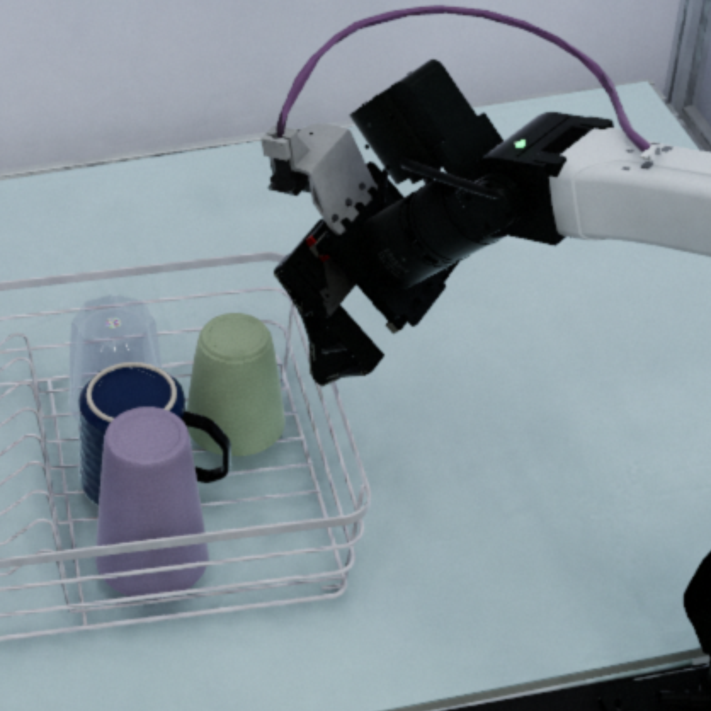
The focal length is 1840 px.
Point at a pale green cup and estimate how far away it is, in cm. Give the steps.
Position in the image: (223, 351)
Edges: (223, 314), (241, 455)
Span in the image = √((241 − 223)² + (455 − 314)²) = 142 px
True span ≈ 11.5 cm
Distance from the camera = focal length × true span ÷ span in the image = 1840 × 11.5 ÷ 142 = 149.0 cm
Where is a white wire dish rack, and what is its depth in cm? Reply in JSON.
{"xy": [165, 541], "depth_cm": 129.3}
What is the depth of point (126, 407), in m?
1.412
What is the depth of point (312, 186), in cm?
129.3
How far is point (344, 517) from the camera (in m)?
1.302
